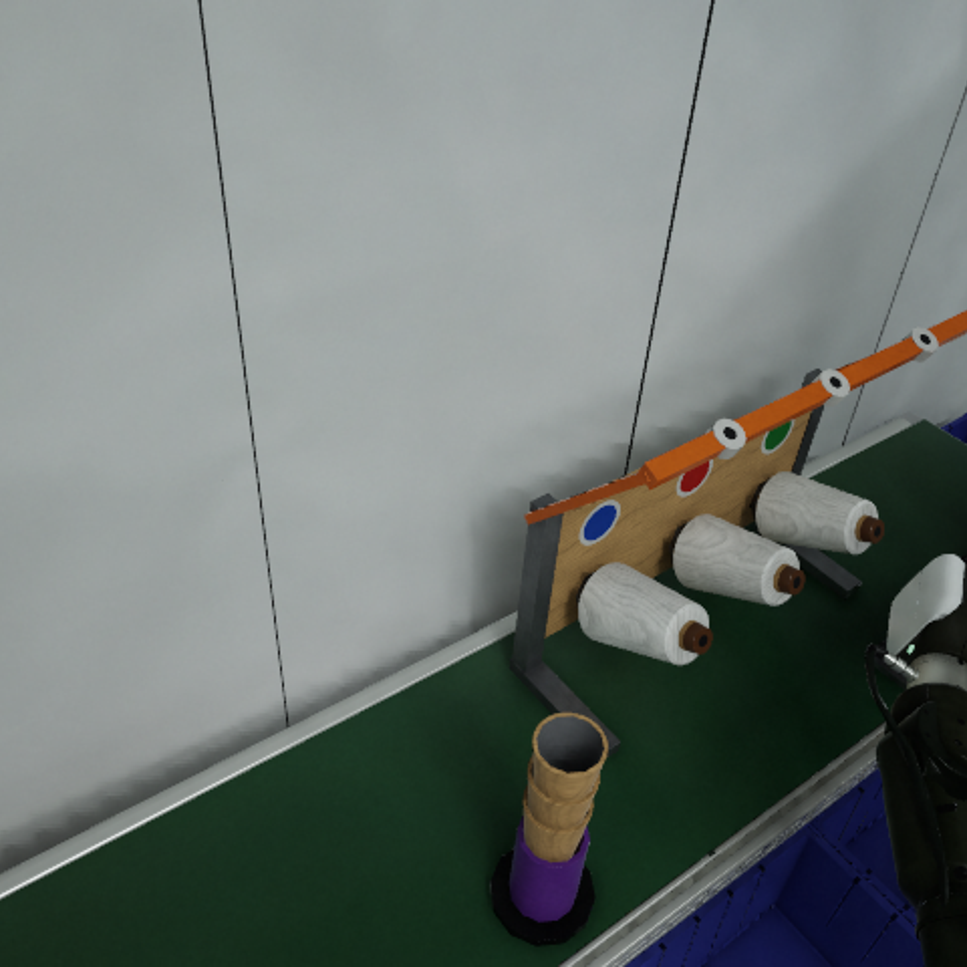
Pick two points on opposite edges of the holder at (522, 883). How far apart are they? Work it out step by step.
Physical size ≈ 8.3 cm
Edge pixels: (493, 875), (593, 891)
Apparent size = √((593 − 493)² + (891 − 875)²) = 101 px
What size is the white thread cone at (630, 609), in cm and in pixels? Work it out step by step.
Physical size ≈ 12.7 cm
Edge pixels: (582, 593), (712, 636)
Apparent size = √((712 − 582)² + (636 − 593)²) = 137 px
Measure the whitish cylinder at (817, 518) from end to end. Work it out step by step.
Physical size ≈ 12.9 cm
Edge pixels: (757, 497), (878, 541)
Apparent size = √((878 − 757)² + (541 − 497)²) = 129 px
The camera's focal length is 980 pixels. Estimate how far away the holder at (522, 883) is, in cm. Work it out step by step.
Distance = focal length × physical size / apparent size = 980 × 8.3 / 101 = 80.5 cm
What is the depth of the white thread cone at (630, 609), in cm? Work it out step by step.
Distance = focal length × physical size / apparent size = 980 × 12.7 / 137 = 90.8 cm
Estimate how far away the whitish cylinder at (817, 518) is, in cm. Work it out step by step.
Distance = focal length × physical size / apparent size = 980 × 12.9 / 129 = 98.0 cm
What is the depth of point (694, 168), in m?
0.876
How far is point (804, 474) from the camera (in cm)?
125.6
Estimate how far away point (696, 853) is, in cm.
84.5
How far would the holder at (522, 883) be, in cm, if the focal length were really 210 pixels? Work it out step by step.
Distance = focal length × physical size / apparent size = 210 × 8.3 / 101 = 17.3 cm
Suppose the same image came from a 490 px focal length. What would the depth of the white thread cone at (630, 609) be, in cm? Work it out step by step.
Distance = focal length × physical size / apparent size = 490 × 12.7 / 137 = 45.4 cm
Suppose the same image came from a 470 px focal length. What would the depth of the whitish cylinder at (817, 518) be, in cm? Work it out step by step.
Distance = focal length × physical size / apparent size = 470 × 12.9 / 129 = 47.0 cm
